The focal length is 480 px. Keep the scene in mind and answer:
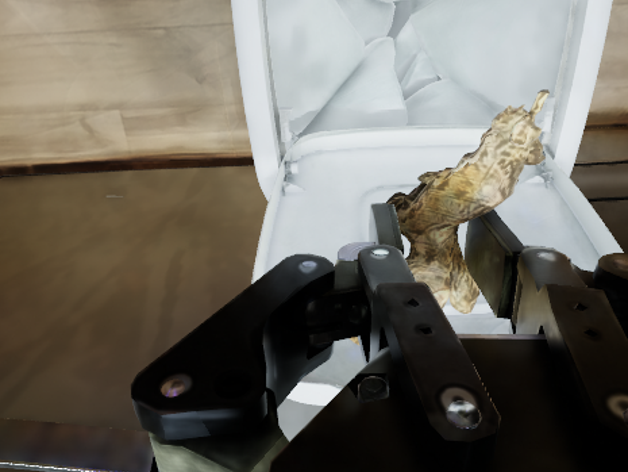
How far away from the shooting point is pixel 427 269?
0.167m

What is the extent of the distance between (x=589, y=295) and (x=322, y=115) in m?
0.573

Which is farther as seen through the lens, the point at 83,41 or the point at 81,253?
the point at 83,41

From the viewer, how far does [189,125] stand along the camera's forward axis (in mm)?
1045

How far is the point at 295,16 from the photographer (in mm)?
528

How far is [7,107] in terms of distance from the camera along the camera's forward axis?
3.457 ft

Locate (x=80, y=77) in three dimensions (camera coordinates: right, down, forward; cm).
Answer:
(-48.1, -32.5, 101.5)

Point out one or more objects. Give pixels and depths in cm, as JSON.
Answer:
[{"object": "ginger root", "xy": [476, 183], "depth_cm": 14.3}]

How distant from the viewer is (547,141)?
458 millimetres

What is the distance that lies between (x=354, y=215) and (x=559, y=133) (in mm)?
206

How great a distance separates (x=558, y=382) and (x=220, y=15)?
3.269ft

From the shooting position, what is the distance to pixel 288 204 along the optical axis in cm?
44.7

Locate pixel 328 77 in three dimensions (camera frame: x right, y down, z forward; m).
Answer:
(0.020, -0.205, 0.628)

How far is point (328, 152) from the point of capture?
517 mm

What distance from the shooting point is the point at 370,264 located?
0.119m

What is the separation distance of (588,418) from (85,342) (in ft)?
1.689

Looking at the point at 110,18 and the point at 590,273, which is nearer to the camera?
the point at 590,273
